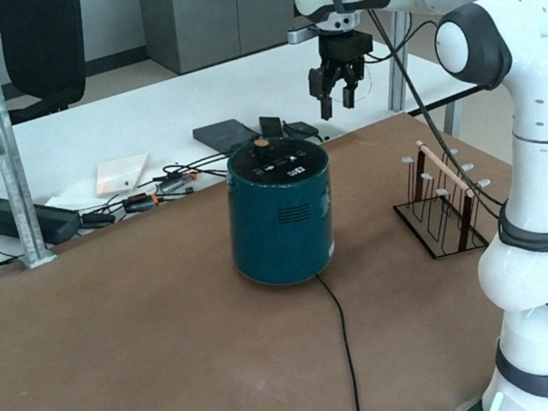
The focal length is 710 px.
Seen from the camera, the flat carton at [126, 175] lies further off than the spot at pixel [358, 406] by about 0.74 m.
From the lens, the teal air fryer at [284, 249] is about 1.49 m away.
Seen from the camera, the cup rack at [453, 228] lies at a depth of 1.71 m.
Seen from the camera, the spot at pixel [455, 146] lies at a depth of 2.06 m.
